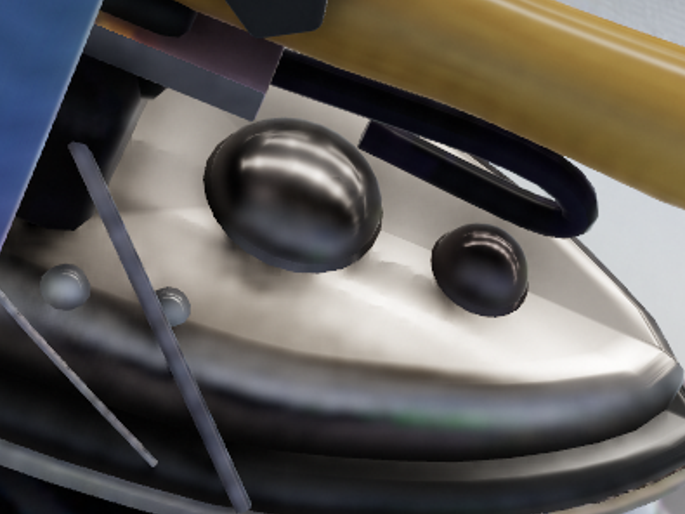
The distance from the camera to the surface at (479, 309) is 39.2 cm.
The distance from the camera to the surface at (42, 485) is 38.5 cm.
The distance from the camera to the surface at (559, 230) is 38.0 cm.
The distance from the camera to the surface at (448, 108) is 36.6 cm.
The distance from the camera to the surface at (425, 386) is 37.7 cm.
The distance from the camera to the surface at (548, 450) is 40.1 cm.
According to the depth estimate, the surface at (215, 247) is 37.9 cm from the camera.
